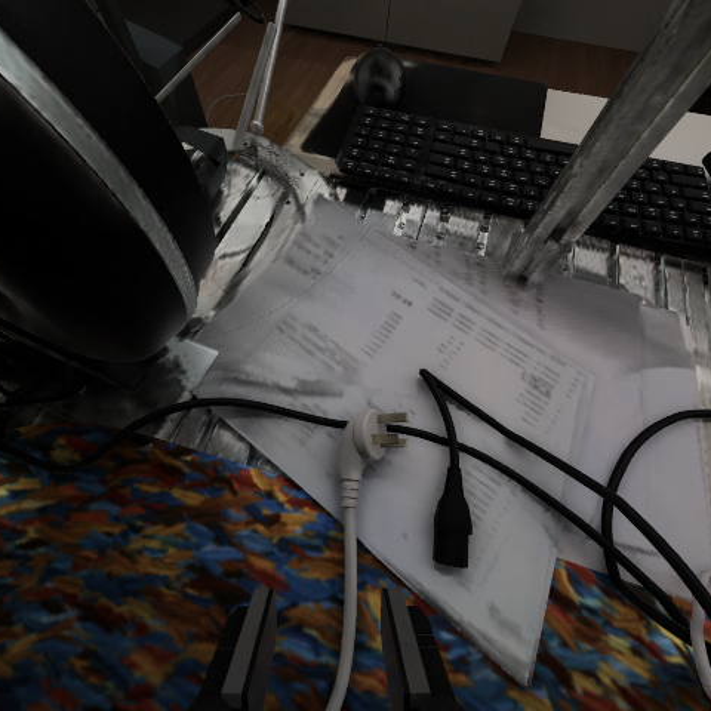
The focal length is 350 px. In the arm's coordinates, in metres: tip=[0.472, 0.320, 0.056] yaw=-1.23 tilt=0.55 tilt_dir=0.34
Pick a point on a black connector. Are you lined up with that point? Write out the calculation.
Black connector: at (454, 511)
Going straight down, the gripper lands at: (330, 579)
Offset right in the picture ≈ 0.075 m
Offset up in the picture ≈ 0.037 m
Picture right, in the arm's axes = (cos(yaw), sin(yaw)) = (cos(-1.23), sin(-1.23)) = (0.334, -0.942)
Picture up, in the arm's axes = (-sin(yaw), cos(yaw)) = (0.942, 0.334)
Move = offset right * picture right + offset up * picture up = 0.075 * (0.334, -0.942) + 0.037 * (0.942, 0.334) = (0.060, -0.058) m
Target = tip + move = (0.472, 0.320) + (0.060, -0.058) = (0.532, 0.262) m
Length of the move = sqrt(0.060^2 + (-0.058)^2) = 0.083 m
Lined up (within 0.02 m)? 0.083 >= 0.02, so no
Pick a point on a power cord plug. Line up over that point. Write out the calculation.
Power cord plug: at (357, 436)
Going straight down, the gripper lands at: (330, 579)
Offset right in the picture ≈ 0.017 m
Offset up in the picture ≈ 0.080 m
Picture right, in the arm's axes = (cos(yaw), sin(yaw)) = (cos(-1.23), sin(-1.23)) = (0.334, -0.942)
Picture up, in the arm's axes = (-sin(yaw), cos(yaw)) = (0.942, 0.334)
Move = offset right * picture right + offset up * picture up = 0.017 * (0.334, -0.942) + 0.080 * (0.942, 0.334) = (0.081, 0.011) m
Target = tip + move = (0.472, 0.320) + (0.081, 0.011) = (0.553, 0.331) m
Length of the move = sqrt(0.081^2 + 0.011^2) = 0.082 m
Lined up already (within 0.02 m)? 0.082 >= 0.02, so no
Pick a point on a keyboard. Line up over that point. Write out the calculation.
Keyboard: at (467, 163)
Going straight down, the gripper lands at: (330, 579)
Offset right in the picture ≈ 0.141 m
Offset up in the picture ≈ 0.371 m
Picture right, in the arm's axes = (cos(yaw), sin(yaw)) = (cos(-1.23), sin(-1.23)) = (0.334, -0.942)
Picture up, in the arm's axes = (-sin(yaw), cos(yaw)) = (0.942, 0.334)
Move = offset right * picture right + offset up * picture up = 0.141 * (0.334, -0.942) + 0.371 * (0.942, 0.334) = (0.397, -0.009) m
Target = tip + move = (0.472, 0.320) + (0.397, -0.009) = (0.869, 0.311) m
Length of the move = sqrt(0.397^2 + (-0.009)^2) = 0.397 m
Lined up already (within 0.02 m)? 0.397 >= 0.02, so no
